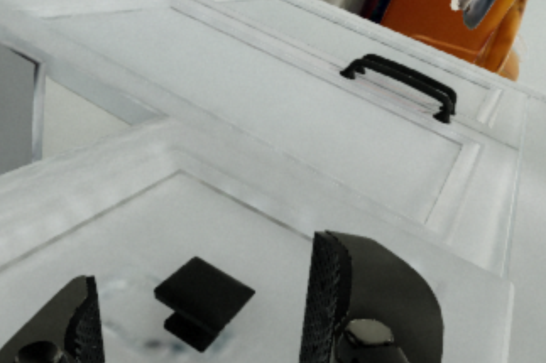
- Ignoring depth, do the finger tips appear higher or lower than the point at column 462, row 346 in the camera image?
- higher
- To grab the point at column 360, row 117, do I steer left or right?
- right
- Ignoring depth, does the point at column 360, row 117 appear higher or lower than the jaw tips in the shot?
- higher
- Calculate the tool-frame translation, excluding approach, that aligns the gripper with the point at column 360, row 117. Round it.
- right 14 centimeters and down 2 centimeters
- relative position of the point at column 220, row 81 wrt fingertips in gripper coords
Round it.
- right 1 centimeter, up 1 centimeter, forward 31 centimeters
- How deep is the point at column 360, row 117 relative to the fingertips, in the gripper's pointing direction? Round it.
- about 32 centimeters
